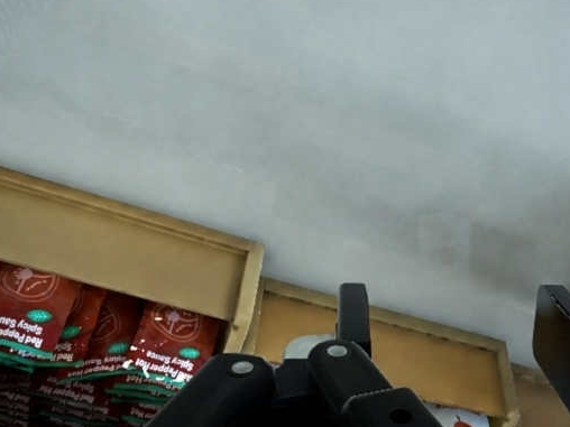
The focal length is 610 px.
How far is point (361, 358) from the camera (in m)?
0.118
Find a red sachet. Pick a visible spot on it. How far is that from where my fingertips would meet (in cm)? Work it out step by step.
Where the fingertips would meet: pixel (447, 313), depth ≈ 17.0 cm
Red sachet: pixel (24, 316), depth ≈ 26.3 cm
Ahead = object depth - fingertip depth = 26.3 - 17.0 = 9.3 cm
Right of the fingertips ≈ -16.8 cm
Down from the fingertips ≈ 1.7 cm
Distance = √(ahead² + right² + down²) = √(9.3² + (-16.8)² + 1.7²) = 19.3 cm
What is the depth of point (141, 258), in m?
0.296
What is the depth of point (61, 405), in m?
0.295
